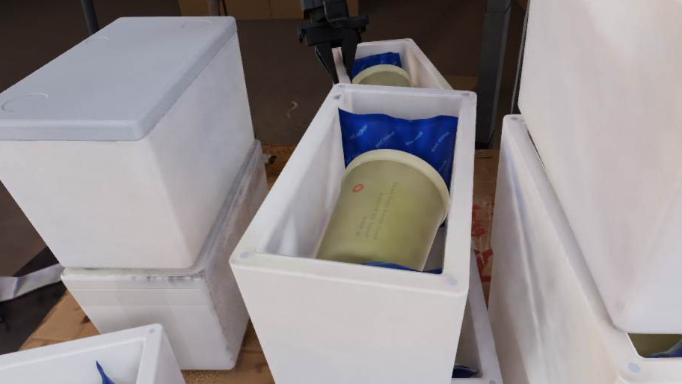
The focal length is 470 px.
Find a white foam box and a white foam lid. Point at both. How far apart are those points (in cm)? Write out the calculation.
White foam box: pixel (106, 218), depth ≈ 41.9 cm
White foam lid: pixel (113, 102), depth ≈ 38.1 cm
Gap in the image plane ≈ 10.2 cm
Depth gap = 41.9 - 38.1 = 3.8 cm
Straight-line distance = √(gap in the image plane² + depth gap²) = √(10.2² + 3.8²) = 10.9 cm
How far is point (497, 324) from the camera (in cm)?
51.8
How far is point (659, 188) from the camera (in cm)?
19.0
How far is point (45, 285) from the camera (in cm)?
137.6
